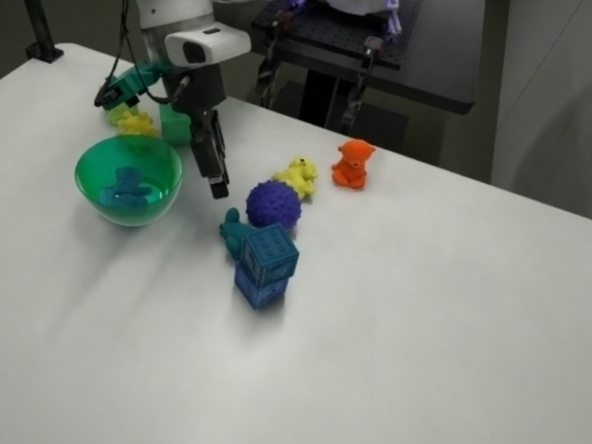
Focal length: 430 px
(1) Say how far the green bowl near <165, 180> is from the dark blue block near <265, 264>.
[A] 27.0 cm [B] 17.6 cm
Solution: A
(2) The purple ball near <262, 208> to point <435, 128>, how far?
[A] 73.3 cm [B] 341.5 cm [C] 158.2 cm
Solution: C
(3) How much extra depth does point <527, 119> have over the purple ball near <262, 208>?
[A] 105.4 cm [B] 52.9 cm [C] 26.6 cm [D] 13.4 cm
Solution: A
